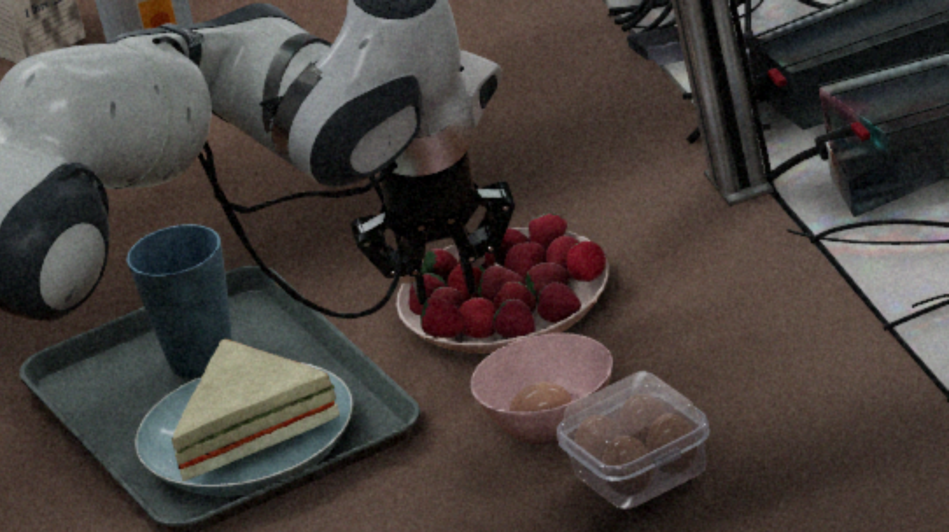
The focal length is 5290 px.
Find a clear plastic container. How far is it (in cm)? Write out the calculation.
Position in the image: (608, 438)
Opposite edges: (571, 456), (689, 400)
Apparent span = sqrt((689 - 571)^2 + (456 - 400)^2) = 131 px
Physical span ≈ 10.5 cm
Distance from the camera = focal length * physical span / apparent span = 5290 * 10.5 / 131 = 424.0 cm
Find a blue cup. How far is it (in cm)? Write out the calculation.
Position in the image: (195, 324)
Opposite edges: (147, 315), (225, 286)
Apparent span = sqrt((225 - 147)^2 + (315 - 286)^2) = 83 px
Physical span ≈ 7.1 cm
Distance from the camera = focal length * physical span / apparent span = 5290 * 7.1 / 83 = 452.5 cm
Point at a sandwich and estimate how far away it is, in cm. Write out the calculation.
Position in the image: (247, 410)
Opposite edges: (178, 421), (309, 367)
Apparent span = sqrt((309 - 178)^2 + (421 - 367)^2) = 142 px
Physical span ≈ 12.0 cm
Distance from the camera = focal length * physical span / apparent span = 5290 * 12.0 / 142 = 447.0 cm
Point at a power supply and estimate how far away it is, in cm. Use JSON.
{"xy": [879, 149], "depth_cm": 455.6}
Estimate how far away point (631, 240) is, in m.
4.576
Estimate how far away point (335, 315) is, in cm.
434.6
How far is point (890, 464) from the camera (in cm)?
420.8
